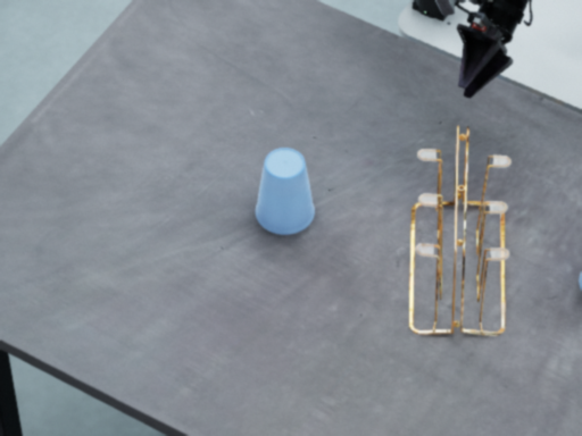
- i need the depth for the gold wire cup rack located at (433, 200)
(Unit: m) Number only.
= 2.97
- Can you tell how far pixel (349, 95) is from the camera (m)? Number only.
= 3.28
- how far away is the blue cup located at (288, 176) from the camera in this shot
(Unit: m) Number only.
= 3.04
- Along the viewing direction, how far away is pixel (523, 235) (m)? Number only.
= 3.12
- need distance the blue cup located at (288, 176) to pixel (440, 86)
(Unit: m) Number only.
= 0.36
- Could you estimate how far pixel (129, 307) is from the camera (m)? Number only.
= 3.04
